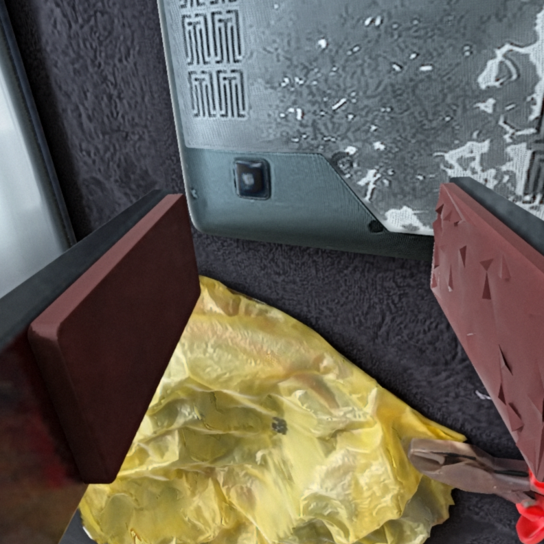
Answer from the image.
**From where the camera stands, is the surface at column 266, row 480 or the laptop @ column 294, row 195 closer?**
The laptop @ column 294, row 195.

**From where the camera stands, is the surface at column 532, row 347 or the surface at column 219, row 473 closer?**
The surface at column 532, row 347.

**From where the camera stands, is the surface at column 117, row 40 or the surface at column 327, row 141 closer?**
The surface at column 327, row 141.

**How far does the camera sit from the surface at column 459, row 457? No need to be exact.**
8 inches.

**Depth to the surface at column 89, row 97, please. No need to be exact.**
8 inches.

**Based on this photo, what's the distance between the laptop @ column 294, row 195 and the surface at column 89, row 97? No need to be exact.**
5 inches.

